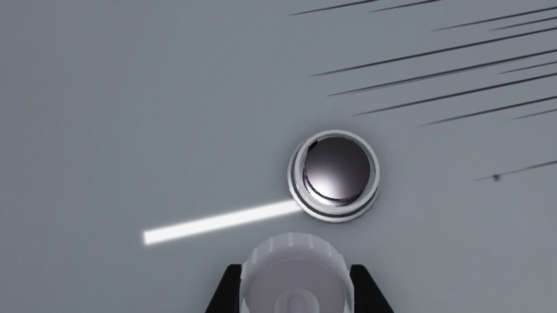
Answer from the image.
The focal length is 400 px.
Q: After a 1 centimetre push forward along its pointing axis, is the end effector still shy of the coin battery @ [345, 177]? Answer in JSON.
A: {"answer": true}
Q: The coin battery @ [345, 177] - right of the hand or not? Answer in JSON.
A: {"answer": true}
